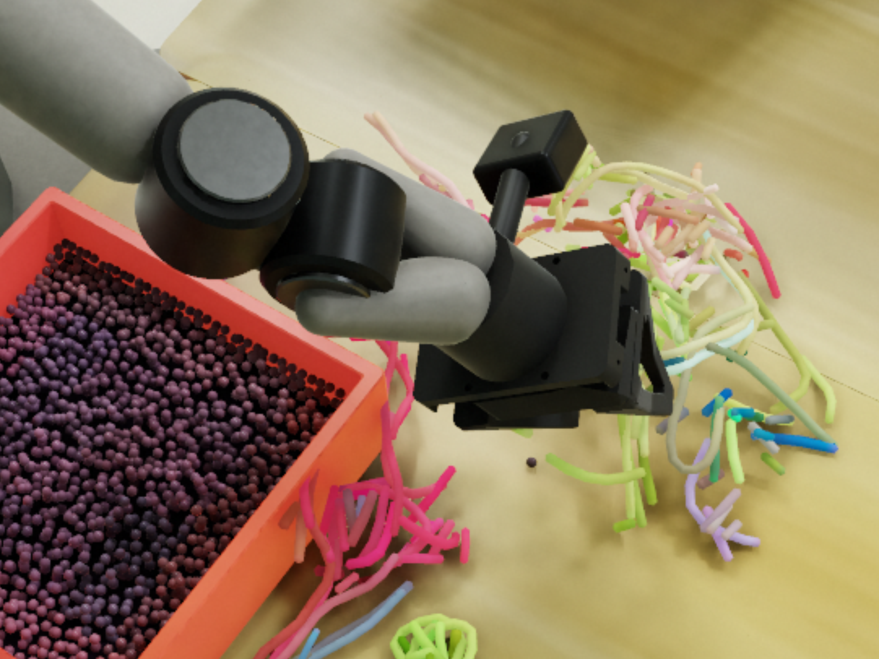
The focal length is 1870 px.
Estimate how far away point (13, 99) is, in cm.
76.1
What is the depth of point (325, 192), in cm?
77.7
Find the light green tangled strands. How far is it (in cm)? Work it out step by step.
Position in the image: (457, 628)
Opposite edges: (396, 658), (476, 651)
Size in the image = √((476 − 396)² + (658 − 651)²) = 80 px
True size ≈ 3.9 cm
Depth = focal length × true size ÷ size in the image = 1870 × 3.9 ÷ 80 = 91.2 cm
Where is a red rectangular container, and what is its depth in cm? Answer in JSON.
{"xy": [252, 549], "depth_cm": 90.4}
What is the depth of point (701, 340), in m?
0.927
